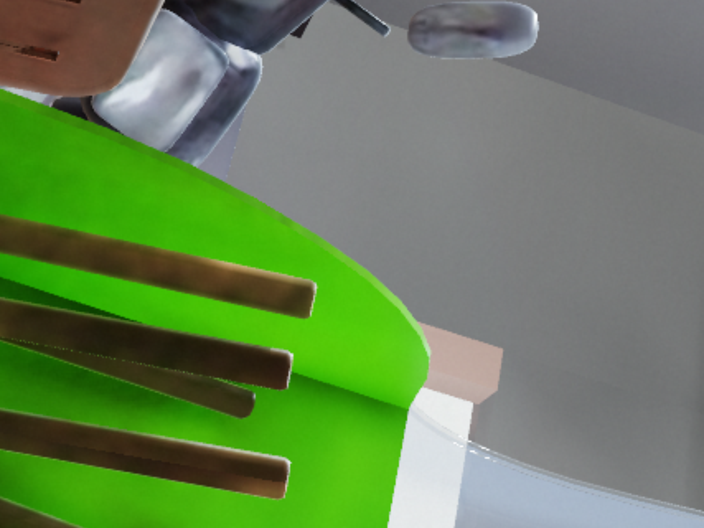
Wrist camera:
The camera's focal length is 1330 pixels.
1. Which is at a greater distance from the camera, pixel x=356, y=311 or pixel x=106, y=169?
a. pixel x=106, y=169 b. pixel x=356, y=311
b
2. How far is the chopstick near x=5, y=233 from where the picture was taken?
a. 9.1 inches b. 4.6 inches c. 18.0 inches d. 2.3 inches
a
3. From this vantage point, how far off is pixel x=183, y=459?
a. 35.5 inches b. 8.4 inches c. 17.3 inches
b
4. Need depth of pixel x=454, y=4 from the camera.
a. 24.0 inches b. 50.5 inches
b
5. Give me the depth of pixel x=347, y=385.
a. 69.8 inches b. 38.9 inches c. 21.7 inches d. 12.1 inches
d
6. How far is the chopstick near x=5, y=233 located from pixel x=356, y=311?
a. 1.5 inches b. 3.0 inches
b
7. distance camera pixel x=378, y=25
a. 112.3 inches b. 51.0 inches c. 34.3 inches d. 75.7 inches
b
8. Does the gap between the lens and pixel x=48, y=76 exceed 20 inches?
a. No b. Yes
b
